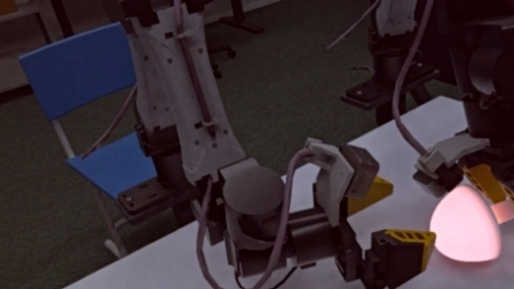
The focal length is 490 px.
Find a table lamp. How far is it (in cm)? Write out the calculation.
Location: (467, 208)
Opposite edges: (455, 259), (484, 198)
Span in the image = sqrt((484 - 455)^2 + (259 - 198)^2) = 68 px
Physical span ≈ 7.8 cm
Distance = focal length * physical span / span in the image = 490 * 7.8 / 68 = 56.2 cm
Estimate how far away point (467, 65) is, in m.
0.504
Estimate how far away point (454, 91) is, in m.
2.368
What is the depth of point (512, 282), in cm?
55.0
